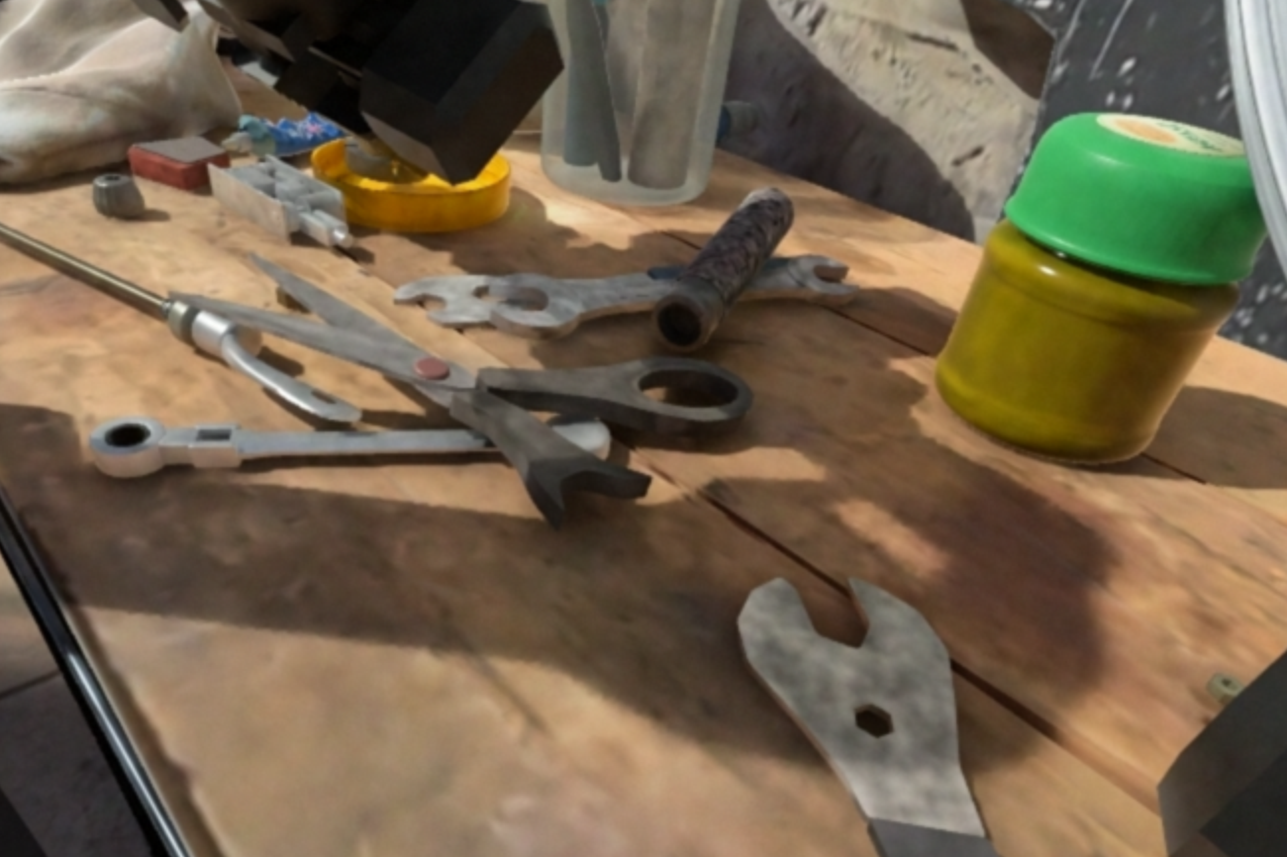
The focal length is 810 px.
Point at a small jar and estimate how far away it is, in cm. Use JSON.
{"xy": [1048, 394], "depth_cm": 25.3}
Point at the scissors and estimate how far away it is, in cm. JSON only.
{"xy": [557, 458], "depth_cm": 21.1}
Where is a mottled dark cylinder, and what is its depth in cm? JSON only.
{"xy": [751, 234], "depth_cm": 31.5}
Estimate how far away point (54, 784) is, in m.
1.145
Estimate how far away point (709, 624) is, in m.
0.194
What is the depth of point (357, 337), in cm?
23.1
